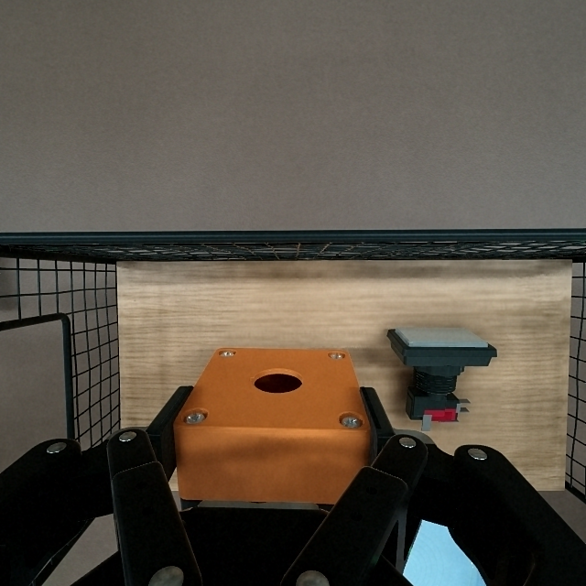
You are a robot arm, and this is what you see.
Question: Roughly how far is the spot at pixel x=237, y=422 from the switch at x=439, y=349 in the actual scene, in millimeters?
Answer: About 118mm.

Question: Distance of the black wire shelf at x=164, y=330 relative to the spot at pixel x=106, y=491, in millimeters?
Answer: About 130mm.

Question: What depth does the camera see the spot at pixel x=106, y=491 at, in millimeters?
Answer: About 105mm.

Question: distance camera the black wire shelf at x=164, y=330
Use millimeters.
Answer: About 227mm.

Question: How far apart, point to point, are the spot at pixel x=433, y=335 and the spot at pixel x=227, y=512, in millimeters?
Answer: About 156mm.

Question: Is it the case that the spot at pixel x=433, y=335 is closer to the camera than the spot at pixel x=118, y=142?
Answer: Yes.

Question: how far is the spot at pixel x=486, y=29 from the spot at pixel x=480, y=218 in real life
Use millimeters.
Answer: About 197mm.

